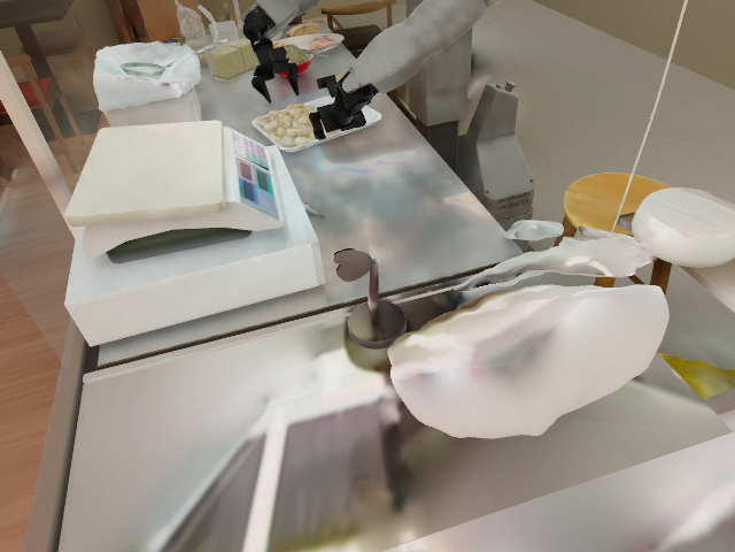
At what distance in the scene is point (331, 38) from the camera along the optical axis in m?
2.077

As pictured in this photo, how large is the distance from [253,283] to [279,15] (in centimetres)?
101.6

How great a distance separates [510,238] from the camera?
3.432ft

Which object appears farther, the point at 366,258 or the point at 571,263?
the point at 571,263

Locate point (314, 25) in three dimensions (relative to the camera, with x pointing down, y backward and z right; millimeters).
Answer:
(-1053, -2236, -225)

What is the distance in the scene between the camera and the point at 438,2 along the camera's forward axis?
1.074 metres

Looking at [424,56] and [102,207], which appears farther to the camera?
[424,56]

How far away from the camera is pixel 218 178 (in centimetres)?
88.8

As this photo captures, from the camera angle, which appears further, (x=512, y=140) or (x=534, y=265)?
(x=512, y=140)

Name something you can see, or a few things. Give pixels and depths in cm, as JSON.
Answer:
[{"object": "scale pan", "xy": [132, 160], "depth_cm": 93.2}, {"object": "round holder", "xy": [384, 327], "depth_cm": 87.8}, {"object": "white box", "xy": [202, 273], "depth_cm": 88.3}, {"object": "white tray", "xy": [371, 116], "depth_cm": 153.0}]

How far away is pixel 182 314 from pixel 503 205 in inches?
53.53

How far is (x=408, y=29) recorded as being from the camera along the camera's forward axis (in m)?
1.104

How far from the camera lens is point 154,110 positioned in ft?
4.590

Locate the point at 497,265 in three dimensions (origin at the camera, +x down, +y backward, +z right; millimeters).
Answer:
(-20, -992, 244)

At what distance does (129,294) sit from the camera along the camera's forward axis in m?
0.865

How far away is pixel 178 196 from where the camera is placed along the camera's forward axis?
2.767ft

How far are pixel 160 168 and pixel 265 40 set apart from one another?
2.617ft

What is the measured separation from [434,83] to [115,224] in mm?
1214
